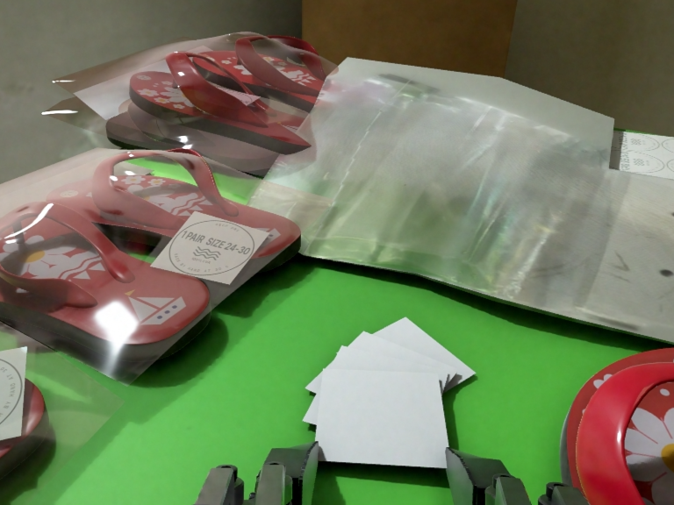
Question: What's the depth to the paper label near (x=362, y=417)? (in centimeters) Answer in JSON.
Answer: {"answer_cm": 24.3}

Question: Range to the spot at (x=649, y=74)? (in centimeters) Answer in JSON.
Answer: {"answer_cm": 148.0}

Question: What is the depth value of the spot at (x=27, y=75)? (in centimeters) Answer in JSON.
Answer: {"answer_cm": 86.2}

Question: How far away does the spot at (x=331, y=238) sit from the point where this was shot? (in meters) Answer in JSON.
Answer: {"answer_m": 0.359}

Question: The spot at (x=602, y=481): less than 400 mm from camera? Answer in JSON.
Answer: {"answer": true}

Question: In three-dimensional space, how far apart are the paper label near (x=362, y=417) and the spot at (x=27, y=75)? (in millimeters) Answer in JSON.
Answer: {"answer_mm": 833}

